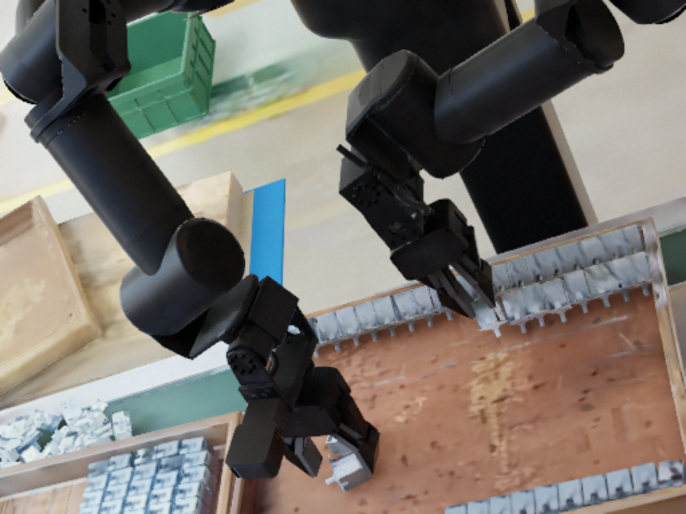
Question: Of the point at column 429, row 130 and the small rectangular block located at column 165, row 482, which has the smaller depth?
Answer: The point at column 429, row 130

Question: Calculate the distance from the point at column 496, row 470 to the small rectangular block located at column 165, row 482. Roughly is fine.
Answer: 0.5 m

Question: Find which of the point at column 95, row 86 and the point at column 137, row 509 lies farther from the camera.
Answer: The point at column 137, row 509

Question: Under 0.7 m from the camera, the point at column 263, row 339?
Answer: No

